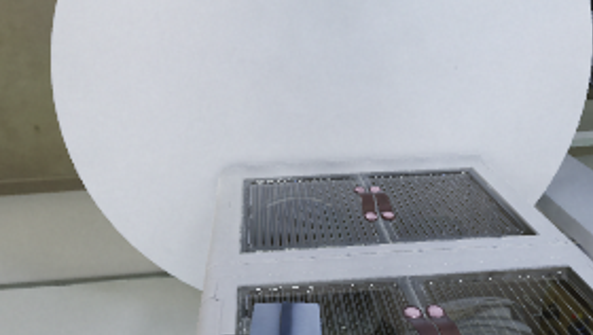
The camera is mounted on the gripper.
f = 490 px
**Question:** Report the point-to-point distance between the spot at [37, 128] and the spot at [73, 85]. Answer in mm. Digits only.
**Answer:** 901

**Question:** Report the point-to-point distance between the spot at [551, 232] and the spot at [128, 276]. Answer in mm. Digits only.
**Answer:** 859

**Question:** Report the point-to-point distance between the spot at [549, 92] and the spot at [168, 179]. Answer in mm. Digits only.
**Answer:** 685

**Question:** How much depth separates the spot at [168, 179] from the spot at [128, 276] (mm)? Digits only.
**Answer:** 263

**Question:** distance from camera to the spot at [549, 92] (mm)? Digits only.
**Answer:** 855

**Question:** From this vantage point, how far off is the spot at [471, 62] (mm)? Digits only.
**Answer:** 819

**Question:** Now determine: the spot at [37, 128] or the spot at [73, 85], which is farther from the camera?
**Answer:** spot at [37, 128]

